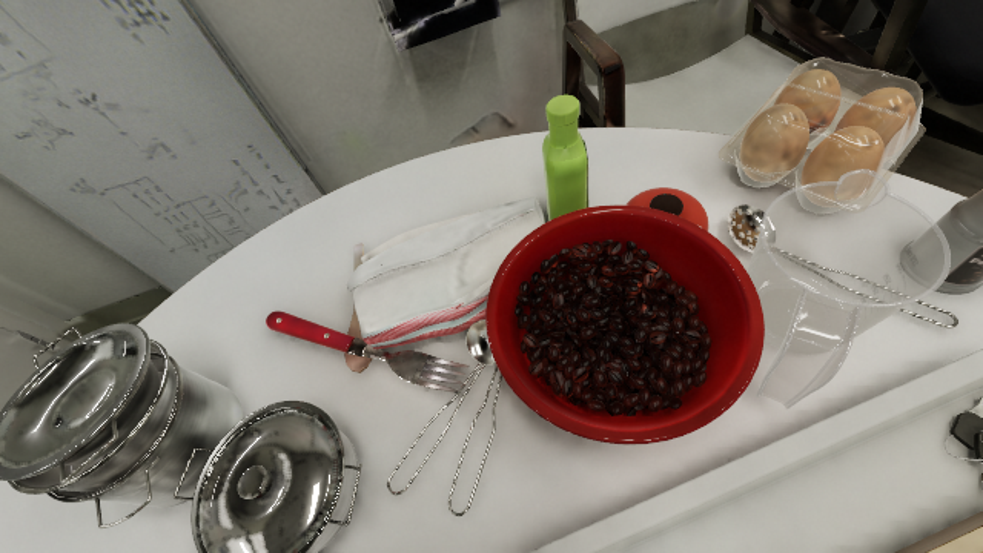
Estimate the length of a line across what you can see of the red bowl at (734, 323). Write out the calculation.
True span ≈ 16.0 cm
Opposite edges: (485, 324), (764, 324)
Apparent span = 764 - 485 = 279 px
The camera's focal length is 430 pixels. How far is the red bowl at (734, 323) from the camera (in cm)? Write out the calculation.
Depth = focal length · true span / apparent span = 430 · 16.0 / 279 = 24.7 cm
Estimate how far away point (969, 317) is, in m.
0.28
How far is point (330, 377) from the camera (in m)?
0.34
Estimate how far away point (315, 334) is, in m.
0.35
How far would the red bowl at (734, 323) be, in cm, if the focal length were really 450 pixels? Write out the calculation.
Depth = focal length · true span / apparent span = 450 · 16.0 / 279 = 25.8 cm
